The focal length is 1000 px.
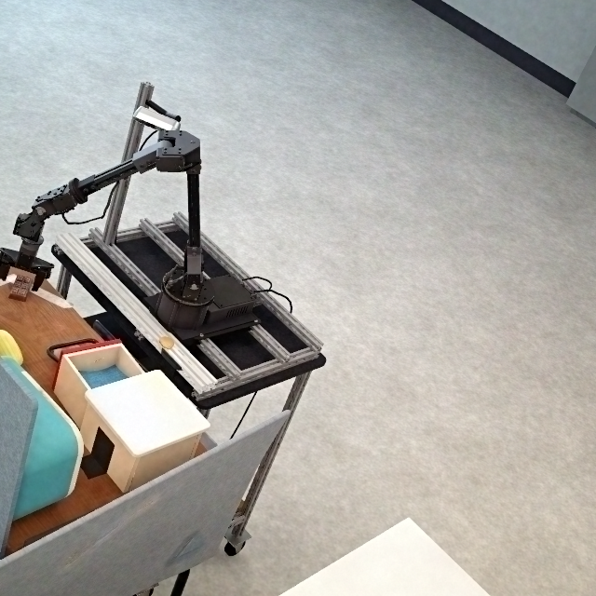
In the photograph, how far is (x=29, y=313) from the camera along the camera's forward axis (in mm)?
1827

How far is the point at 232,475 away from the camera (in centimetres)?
163.9

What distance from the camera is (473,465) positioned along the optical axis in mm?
2948

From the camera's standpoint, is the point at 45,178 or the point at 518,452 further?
the point at 45,178

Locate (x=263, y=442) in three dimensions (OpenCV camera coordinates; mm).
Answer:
(-57, 236, 1628)

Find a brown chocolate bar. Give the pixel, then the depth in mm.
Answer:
[22, 291], 1848 mm

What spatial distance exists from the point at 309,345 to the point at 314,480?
76.8 cm

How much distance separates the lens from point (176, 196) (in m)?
3.641

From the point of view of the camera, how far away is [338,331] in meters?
3.282

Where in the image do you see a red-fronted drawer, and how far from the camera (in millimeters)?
[69,394], 1642 millimeters

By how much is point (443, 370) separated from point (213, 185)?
115.3 cm

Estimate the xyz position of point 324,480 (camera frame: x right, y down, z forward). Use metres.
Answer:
(0.071, 0.493, 2.694)

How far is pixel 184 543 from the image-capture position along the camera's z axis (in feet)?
5.604

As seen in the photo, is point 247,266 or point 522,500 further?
point 247,266

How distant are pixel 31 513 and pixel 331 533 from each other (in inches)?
47.86

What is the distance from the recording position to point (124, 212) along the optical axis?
11.304 feet

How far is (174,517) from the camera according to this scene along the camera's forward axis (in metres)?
1.588

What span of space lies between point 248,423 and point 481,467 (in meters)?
0.719

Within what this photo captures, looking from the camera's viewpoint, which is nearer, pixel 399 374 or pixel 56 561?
pixel 56 561
